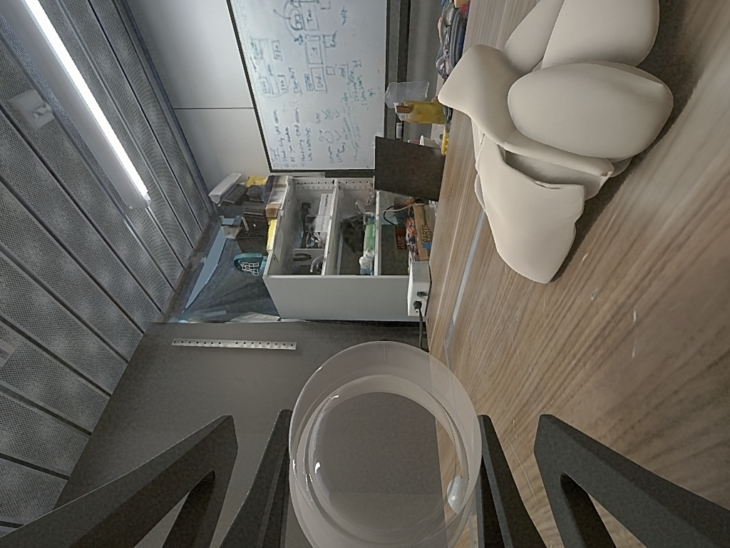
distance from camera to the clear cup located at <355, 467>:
10.8 cm
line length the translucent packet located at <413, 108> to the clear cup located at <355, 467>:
83.4 cm
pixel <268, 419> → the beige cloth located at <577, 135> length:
200.7 cm
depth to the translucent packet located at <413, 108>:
81.3 cm
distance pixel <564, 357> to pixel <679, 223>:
12.1 cm
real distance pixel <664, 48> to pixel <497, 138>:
7.6 cm
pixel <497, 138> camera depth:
20.0 cm
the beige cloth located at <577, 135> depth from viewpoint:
17.0 cm
